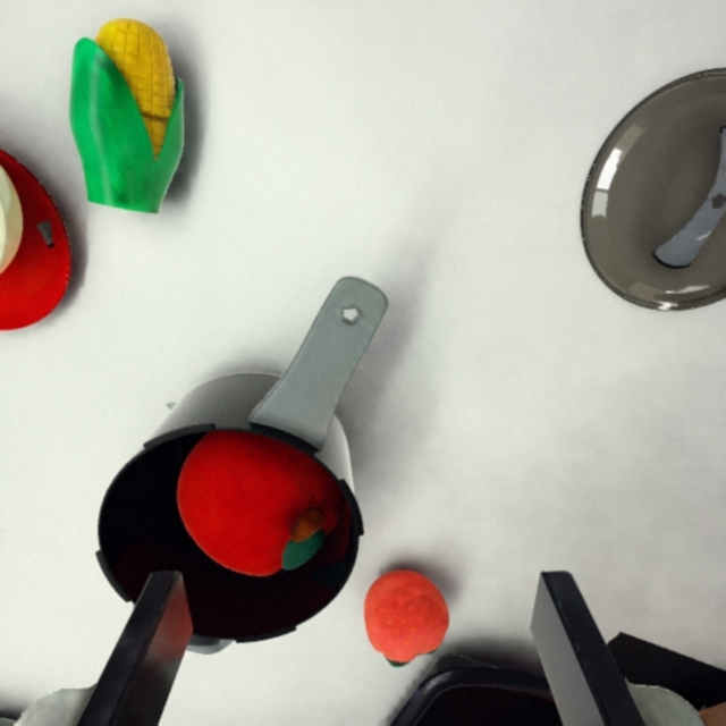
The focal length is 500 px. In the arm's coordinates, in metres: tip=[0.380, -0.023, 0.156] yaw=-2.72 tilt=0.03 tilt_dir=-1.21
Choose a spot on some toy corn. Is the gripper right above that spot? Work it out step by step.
Toy corn: pixel (127, 135)
Going straight down, the gripper lands at: (362, 352)
Error right in the picture: about -0.095 m
Error up in the picture: about 0.110 m
Picture right, in the arm's axes = (cos(yaw), sin(yaw)) = (cos(-2.72), sin(-2.72)) = (-0.912, -0.409)
Picture up, in the arm's axes = (-sin(yaw), cos(yaw)) = (0.409, -0.912)
Move = error right * picture right + error up * picture up = -0.095 * (-0.912, -0.409) + 0.110 * (0.409, -0.912) = (0.132, -0.061) m
Target = tip + move = (0.380, -0.023) + (0.132, -0.061) = (0.512, -0.084) m
Distance to move = sqrt(0.132^2 + (-0.061)^2) = 0.145 m
Lined up (within 0.02 m)? 0.145 >= 0.02, so no
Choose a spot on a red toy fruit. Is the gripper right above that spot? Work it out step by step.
Red toy fruit: pixel (411, 629)
Going straight down, the gripper lands at: (362, 352)
Error right in the picture: about 0.029 m
Error up in the picture: about -0.160 m
Picture right, in the arm's axes = (cos(yaw), sin(yaw)) = (cos(-2.72), sin(-2.72)) = (-0.912, -0.409)
Picture up, in the arm's axes = (-sin(yaw), cos(yaw)) = (0.409, -0.912)
Move = error right * picture right + error up * picture up = 0.029 * (-0.912, -0.409) + (-0.160) * (0.409, -0.912) = (-0.092, 0.134) m
Target = tip + move = (0.380, -0.023) + (-0.092, 0.134) = (0.288, 0.111) m
Distance to move = sqrt((-0.092)^2 + 0.134^2) = 0.163 m
Lined up (within 0.02 m)? 0.163 >= 0.02, so no
